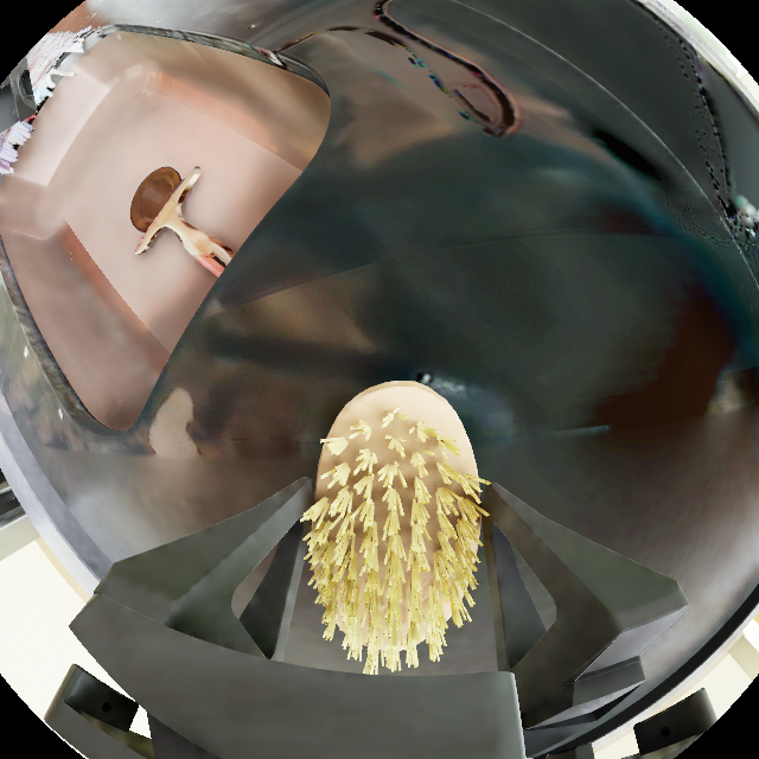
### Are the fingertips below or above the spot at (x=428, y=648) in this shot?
The fingertips appear above the spot at (x=428, y=648) in the shot.

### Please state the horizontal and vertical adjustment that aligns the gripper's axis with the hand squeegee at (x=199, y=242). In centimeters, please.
Move the gripper 19.4 cm to the left and 10.2 cm up.

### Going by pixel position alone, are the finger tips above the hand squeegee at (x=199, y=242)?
No.

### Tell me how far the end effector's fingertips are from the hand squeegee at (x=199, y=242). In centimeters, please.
I estimate 29.5 cm.

